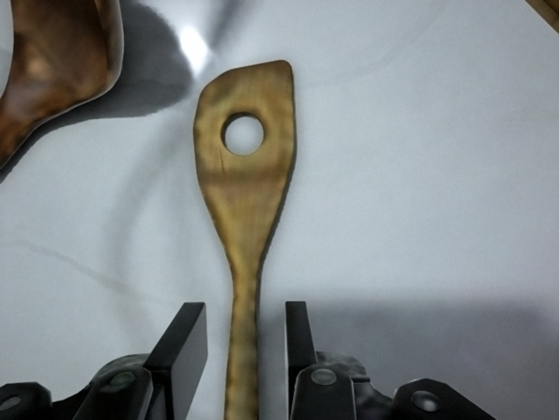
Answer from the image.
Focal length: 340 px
<question>What's the z-distance of the light wooden turner located at (244, 189) from the camera? Roughly is fine.</question>
<answer>~20 centimeters.</answer>
<question>What depth would a depth sensor at the camera report for the spot at (472, 205)? Roughly is fine.</question>
<answer>~20 centimeters.</answer>
<question>Using depth, how far is the spot at (244, 221) from the light wooden turner located at (244, 189)? Roughly is fine.</question>
<answer>~2 centimeters.</answer>
<question>what depth is the spot at (4, 121) at
Roughly is fine.</question>
<answer>~19 centimeters.</answer>
<question>Estimate the distance from the camera to the spot at (476, 55). Roughly is fine.</question>
<answer>~19 centimeters.</answer>
<question>Give me the depth of the spot at (482, 218). Roughly is fine.</question>
<answer>~20 centimeters.</answer>
<question>What distance is the spot at (244, 221) from the camera at? Roughly is fine.</question>
<answer>~20 centimeters.</answer>
